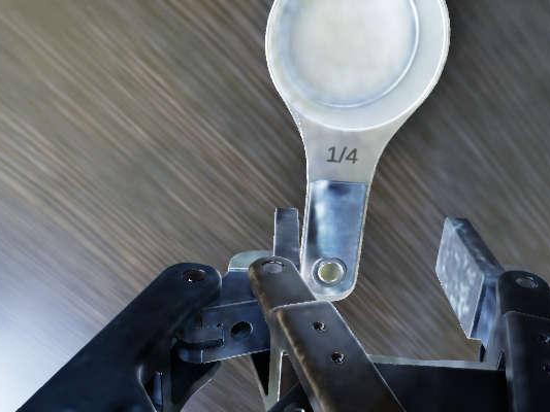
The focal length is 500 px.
closer one? pixel column 87, row 187 / pixel column 312, row 174

pixel column 312, row 174

Of pixel column 432, row 174 and pixel column 173, row 361, which sits deeper in the scene?

pixel column 432, row 174

Is pixel column 523, row 44 less than 8.2 cm out from the lens? Return a boolean.

False

Tell me how far into the scene pixel column 67, row 169 sits, measured from the camera. In centimeters, please. Round it. Leave out the unit.

21

Check whether the distance from the camera to pixel column 537, row 165 is below 50 cm. Return a boolean.

True

What distance separates pixel column 537, row 165 from pixel column 432, row 174? In centimeters, please. Round it. Leave out the unit.

4

